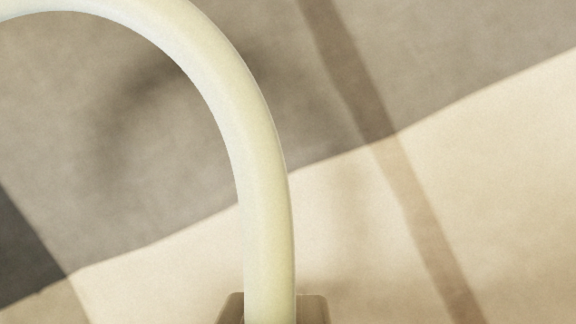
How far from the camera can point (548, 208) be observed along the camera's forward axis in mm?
115

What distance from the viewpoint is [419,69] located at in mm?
113

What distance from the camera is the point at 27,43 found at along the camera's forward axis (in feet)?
0.390

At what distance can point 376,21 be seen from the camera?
11.3 centimetres

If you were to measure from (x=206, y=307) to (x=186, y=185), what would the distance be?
0.028m

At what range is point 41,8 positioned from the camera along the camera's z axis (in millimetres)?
74

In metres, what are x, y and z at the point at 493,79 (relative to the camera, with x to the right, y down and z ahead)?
(0.040, -0.016, 0.111)

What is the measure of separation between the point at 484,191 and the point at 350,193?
0.087ft

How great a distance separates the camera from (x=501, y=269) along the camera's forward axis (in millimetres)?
119

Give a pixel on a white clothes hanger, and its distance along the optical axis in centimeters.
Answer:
(246, 114), 7.3 centimeters

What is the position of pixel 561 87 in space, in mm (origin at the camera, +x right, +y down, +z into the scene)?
(52, -14, 110)

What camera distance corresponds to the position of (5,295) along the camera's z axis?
0.131 metres

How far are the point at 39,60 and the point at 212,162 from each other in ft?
0.132

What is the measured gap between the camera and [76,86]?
120mm

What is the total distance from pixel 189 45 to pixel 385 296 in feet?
0.240
